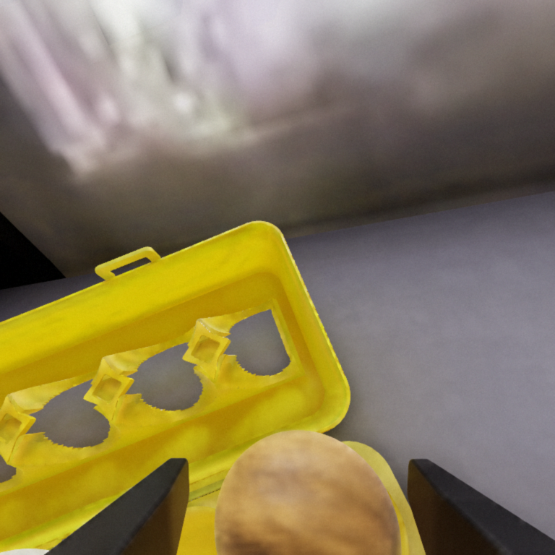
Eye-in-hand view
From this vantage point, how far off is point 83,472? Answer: 15.9cm
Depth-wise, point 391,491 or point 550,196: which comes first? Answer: point 391,491
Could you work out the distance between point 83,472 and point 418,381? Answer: 15.3cm
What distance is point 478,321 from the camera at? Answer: 16.9cm
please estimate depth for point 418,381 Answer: 15.4cm
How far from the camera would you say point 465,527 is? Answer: 6.1cm
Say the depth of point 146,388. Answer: 20.2cm
